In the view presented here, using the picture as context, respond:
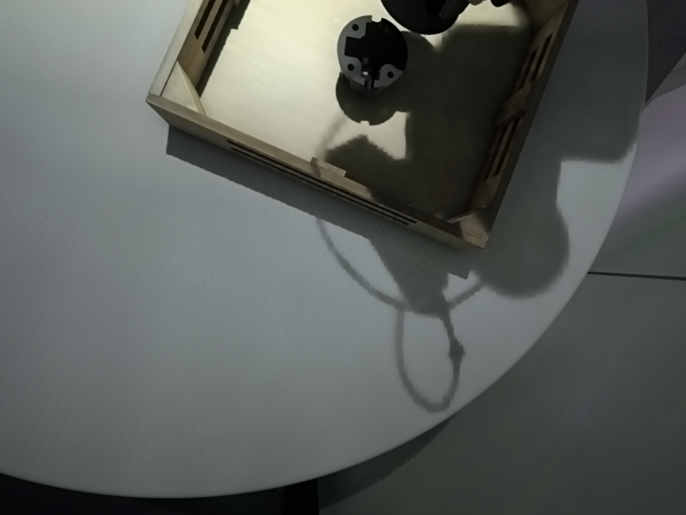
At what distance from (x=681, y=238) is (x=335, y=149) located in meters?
0.865

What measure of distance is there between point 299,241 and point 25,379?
0.260 meters

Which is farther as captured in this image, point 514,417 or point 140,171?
point 514,417

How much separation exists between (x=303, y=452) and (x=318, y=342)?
4.13 inches

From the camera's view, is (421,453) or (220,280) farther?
(421,453)

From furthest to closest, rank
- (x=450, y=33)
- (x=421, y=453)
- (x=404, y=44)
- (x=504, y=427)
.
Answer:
1. (x=421, y=453)
2. (x=504, y=427)
3. (x=450, y=33)
4. (x=404, y=44)

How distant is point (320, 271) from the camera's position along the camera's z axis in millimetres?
353

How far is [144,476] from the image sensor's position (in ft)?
1.108

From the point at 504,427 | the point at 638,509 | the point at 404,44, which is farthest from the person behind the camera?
the point at 504,427

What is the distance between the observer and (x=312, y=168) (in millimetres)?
301

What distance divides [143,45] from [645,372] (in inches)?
32.85

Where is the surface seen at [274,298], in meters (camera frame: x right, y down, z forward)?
(-0.064, 0.038, 0.349)

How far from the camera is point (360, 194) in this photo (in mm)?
305

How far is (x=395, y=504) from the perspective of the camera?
2.664ft

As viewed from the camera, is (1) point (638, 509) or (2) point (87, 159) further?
(1) point (638, 509)

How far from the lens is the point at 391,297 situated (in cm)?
36.0

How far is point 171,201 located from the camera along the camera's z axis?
33.9 centimetres

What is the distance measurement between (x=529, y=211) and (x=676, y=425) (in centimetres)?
42.2

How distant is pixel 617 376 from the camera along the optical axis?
0.637m

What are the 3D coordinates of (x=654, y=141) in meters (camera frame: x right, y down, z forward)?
(1.080, -0.400, 1.222)

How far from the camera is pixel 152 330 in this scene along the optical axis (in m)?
0.338

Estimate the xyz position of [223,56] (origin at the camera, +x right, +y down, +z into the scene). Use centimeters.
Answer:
(-11.0, -18.5, 34.2)

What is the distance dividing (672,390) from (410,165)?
562mm
